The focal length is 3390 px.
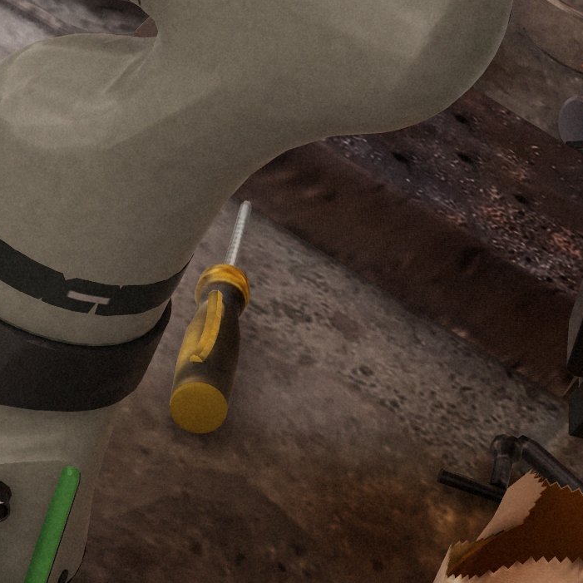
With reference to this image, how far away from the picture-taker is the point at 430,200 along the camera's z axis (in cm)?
183.2

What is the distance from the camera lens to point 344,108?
131.6 centimetres

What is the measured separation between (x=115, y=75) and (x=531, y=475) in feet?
1.04

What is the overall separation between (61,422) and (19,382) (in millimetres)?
34

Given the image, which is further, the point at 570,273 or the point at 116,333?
the point at 570,273

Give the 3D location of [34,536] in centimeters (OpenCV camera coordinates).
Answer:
(-11.1, 10.6, 146.2)

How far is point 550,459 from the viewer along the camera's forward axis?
1764 mm

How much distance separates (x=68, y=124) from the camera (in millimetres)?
1361

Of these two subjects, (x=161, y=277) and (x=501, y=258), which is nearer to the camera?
(x=161, y=277)

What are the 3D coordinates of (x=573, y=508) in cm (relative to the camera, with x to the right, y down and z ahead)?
(13.1, 10.1, 157.1)

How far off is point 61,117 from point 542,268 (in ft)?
1.70

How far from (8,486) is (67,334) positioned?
7.6 centimetres

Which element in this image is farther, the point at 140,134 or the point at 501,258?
the point at 501,258

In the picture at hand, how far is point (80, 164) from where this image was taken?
135.8 cm

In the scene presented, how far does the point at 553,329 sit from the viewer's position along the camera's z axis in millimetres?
1821

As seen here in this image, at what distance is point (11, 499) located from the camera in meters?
1.44

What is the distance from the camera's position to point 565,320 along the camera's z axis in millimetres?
1816
